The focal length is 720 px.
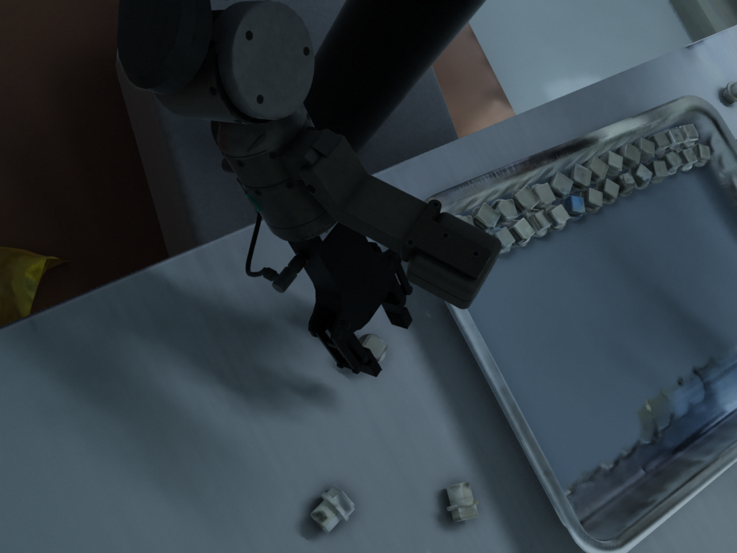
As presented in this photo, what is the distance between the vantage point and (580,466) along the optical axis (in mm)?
655

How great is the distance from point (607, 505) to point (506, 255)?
0.810ft

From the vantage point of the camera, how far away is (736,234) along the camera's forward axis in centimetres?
82.2

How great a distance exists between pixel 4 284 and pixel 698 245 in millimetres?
939

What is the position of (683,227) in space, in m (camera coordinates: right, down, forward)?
(0.352, -0.055, 0.799)

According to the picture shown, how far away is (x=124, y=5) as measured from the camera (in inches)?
14.41

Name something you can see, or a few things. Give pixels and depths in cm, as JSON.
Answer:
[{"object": "plug", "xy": [634, 158], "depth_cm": 76.3}]

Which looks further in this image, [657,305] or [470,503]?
[657,305]

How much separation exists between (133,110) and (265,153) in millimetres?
811

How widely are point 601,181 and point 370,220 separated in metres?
0.422

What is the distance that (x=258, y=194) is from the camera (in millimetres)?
435

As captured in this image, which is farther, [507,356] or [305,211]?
[507,356]

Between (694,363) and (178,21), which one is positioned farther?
(694,363)

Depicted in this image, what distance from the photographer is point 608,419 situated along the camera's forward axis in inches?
26.84

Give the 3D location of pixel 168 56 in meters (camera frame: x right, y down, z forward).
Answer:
(-0.095, -0.105, 0.340)

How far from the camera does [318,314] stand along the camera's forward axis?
517 millimetres

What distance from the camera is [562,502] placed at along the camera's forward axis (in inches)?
23.07

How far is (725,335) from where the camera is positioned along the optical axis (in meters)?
0.768
